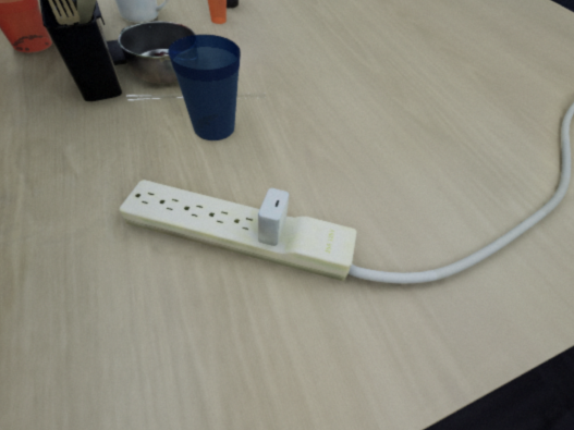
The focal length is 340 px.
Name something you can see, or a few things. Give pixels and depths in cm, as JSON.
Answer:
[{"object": "cream power strip", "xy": [327, 255], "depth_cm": 34.1}, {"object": "white power cord", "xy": [452, 269], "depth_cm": 36.6}, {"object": "white mug", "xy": [142, 1], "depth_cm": 63.8}, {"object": "blue cup", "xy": [195, 70], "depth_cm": 37.8}]

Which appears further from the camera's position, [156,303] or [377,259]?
[377,259]

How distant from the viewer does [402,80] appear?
0.622m

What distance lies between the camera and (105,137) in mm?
468

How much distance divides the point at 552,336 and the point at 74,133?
2.054ft

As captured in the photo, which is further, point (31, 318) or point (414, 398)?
point (31, 318)

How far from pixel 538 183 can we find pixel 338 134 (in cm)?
30.5

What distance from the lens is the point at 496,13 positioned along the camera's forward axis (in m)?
0.875

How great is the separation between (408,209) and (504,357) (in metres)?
0.188

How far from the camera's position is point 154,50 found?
601mm

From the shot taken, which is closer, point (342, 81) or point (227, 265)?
point (227, 265)

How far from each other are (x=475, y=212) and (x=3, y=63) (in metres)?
0.756

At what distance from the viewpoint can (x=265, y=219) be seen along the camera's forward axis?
0.318 meters

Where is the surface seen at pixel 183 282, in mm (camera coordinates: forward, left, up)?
(350, 104, -68)

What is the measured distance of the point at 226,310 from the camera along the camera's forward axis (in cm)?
33.6

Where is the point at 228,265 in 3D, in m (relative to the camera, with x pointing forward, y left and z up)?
(0.365, 0.062, -0.053)

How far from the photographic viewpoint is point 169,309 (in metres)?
0.333

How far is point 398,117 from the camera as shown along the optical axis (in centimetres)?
54.9
